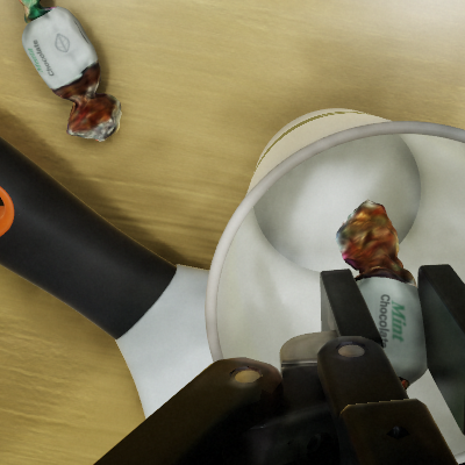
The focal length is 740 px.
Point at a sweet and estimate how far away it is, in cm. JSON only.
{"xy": [55, 43], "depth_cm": 23.9}
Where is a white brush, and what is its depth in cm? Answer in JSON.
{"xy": [19, 238], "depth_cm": 23.8}
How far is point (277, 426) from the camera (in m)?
0.12
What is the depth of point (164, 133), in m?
0.26
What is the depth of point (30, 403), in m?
0.30
